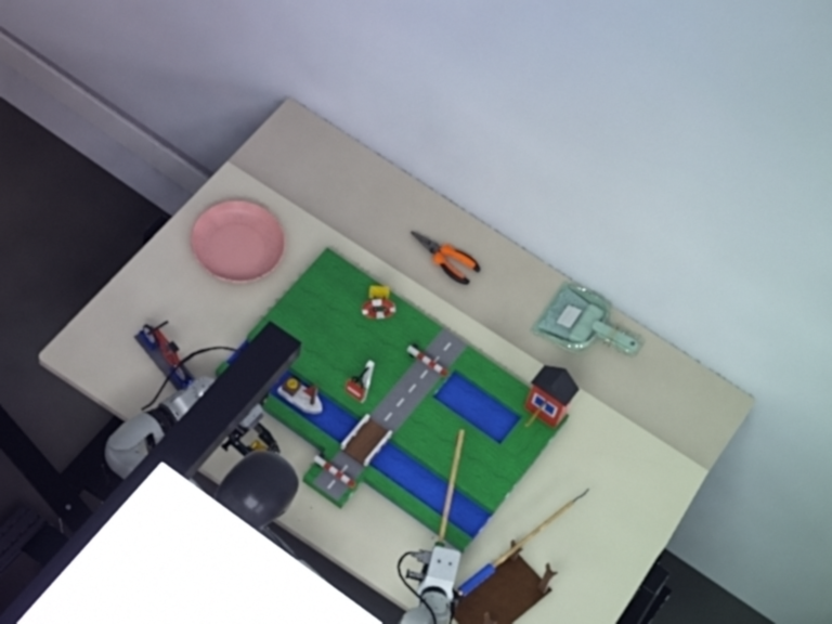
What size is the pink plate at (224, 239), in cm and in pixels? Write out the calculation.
Real span ≈ 18.9 cm
Edge pixels: (190, 242), (284, 242)
Span in the image = 284 - 190 = 94 px
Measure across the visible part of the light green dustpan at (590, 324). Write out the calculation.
Real span ≈ 21.4 cm
Edge pixels: (547, 304), (641, 348)
Span in the image = √((641 - 547)² + (348 - 304)²) = 104 px
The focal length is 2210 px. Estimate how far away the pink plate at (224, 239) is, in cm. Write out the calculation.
Distance from the camera = focal length · real span / span in the image = 2210 · 18.9 / 94 = 444.4 cm
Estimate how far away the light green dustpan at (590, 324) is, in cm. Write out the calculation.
Distance from the camera = focal length · real span / span in the image = 2210 · 21.4 / 104 = 454.8 cm
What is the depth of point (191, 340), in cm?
433.1
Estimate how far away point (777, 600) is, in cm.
498.4
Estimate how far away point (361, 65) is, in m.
4.418
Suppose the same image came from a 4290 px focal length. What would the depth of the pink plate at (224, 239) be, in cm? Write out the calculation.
Distance from the camera = focal length · real span / span in the image = 4290 · 18.9 / 94 = 862.6 cm
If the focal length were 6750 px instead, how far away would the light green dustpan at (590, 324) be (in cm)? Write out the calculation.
Distance from the camera = focal length · real span / span in the image = 6750 · 21.4 / 104 = 1388.9 cm
